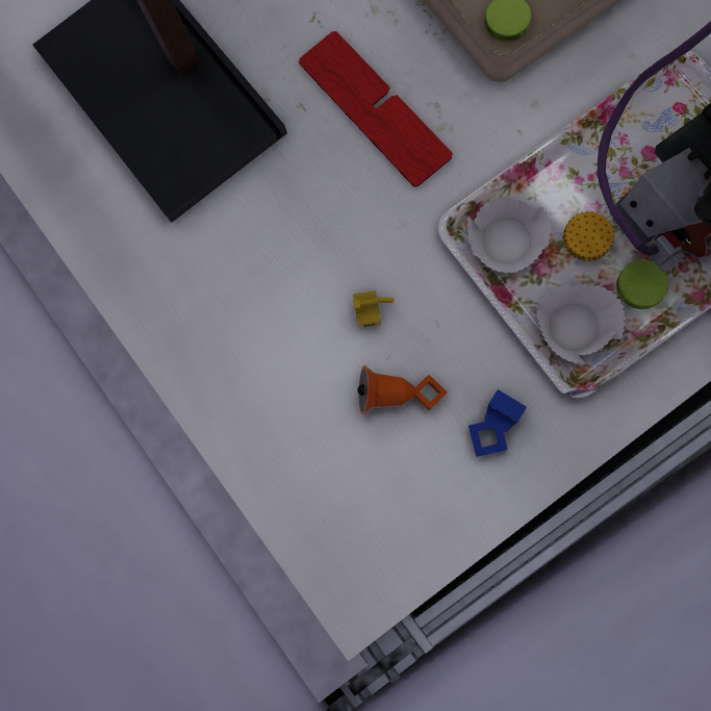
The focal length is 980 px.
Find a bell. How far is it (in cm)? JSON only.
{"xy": [370, 386], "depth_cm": 86.8}
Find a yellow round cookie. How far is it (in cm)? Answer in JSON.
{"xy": [587, 234], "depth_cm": 90.0}
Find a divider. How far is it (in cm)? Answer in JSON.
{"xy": [423, 155], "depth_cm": 94.7}
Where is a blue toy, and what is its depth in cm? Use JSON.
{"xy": [498, 416], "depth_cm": 88.0}
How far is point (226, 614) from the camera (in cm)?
76.9
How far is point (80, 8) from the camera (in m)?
1.002
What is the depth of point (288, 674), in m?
0.835
